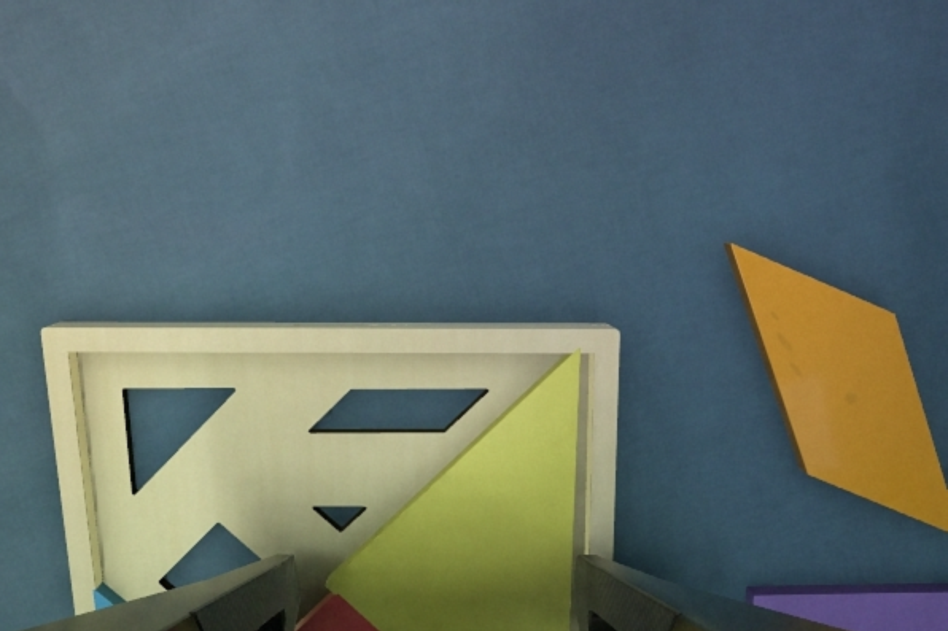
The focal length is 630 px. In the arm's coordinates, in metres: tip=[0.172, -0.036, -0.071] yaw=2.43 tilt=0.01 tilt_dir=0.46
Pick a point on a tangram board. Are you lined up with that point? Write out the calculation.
Tangram board: pixel (277, 499)
Where the gripper would land: (436, 570)
Gap right in the picture ≈ -0.039 m
Gap up in the picture ≈ 0.016 m
Picture right, in the arm's axes = (cos(yaw), sin(yaw)) = (cos(2.43), sin(2.43)) = (-0.757, 0.653)
Picture up, in the arm's axes = (-sin(yaw), cos(yaw)) = (-0.653, -0.757)
Move = gap right × picture right + gap up × picture up = -0.039 × (-0.757, 0.653) + 0.016 × (-0.653, -0.757) = (0.019, -0.038) m
New position = tip + move = (0.172, -0.036) + (0.019, -0.038) = (0.191, -0.074) m
Length of the move = √(0.019² + (-0.038)²) = 0.042 m
Lined up (within 0.02 m)? 0.042 ≥ 0.02, so no
